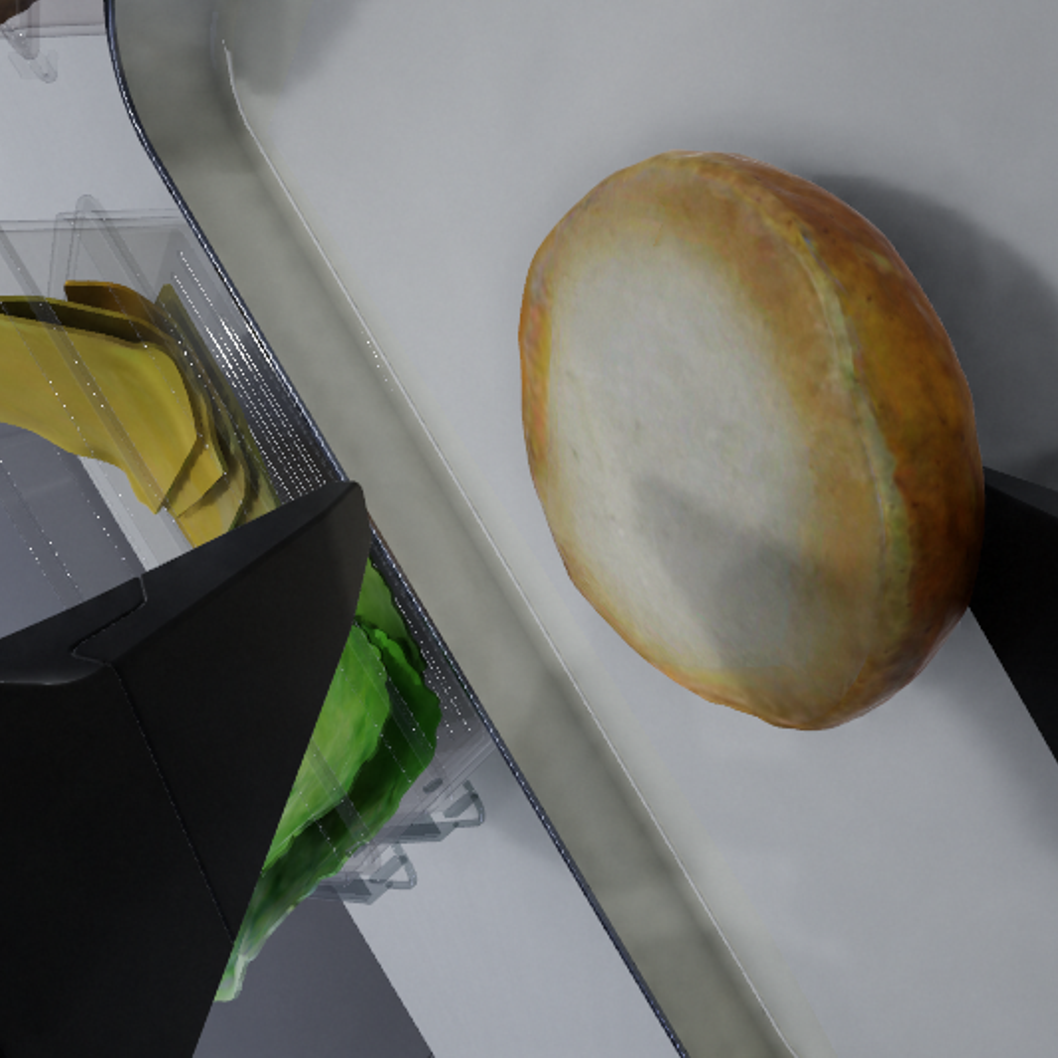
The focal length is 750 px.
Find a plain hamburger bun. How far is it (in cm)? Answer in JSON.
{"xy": [693, 517], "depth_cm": 12.2}
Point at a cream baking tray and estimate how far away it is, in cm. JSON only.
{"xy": [699, 937], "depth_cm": 22.1}
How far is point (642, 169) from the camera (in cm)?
11.1
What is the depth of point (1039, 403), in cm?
11.5
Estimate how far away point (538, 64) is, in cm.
14.7
